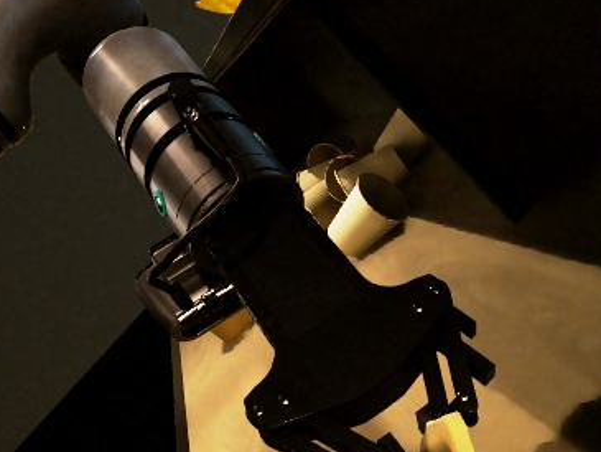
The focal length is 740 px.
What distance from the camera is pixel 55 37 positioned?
0.397m

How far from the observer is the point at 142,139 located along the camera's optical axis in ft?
1.110

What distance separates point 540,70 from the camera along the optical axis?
0.626m

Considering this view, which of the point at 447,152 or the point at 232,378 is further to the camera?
the point at 232,378

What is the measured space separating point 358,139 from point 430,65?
2.766ft

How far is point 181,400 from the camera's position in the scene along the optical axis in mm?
1077

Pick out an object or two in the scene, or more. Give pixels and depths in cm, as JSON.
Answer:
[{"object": "white paper cup", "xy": [349, 235], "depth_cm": 88.9}]

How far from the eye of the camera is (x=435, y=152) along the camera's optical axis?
38.62 inches

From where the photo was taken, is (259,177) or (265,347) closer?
(259,177)

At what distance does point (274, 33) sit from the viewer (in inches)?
62.72

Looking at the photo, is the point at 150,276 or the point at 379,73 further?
the point at 379,73

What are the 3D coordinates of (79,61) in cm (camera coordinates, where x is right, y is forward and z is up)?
(-12.3, 42.0, 9.1)

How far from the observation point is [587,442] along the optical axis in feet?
1.263

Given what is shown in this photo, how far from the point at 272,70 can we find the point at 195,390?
0.940 metres

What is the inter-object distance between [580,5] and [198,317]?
48.3cm

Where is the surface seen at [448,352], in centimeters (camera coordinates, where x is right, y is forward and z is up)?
(5.4, 26.6, -4.6)

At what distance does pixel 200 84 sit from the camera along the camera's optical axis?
353 millimetres

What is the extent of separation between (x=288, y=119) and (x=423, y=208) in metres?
0.983
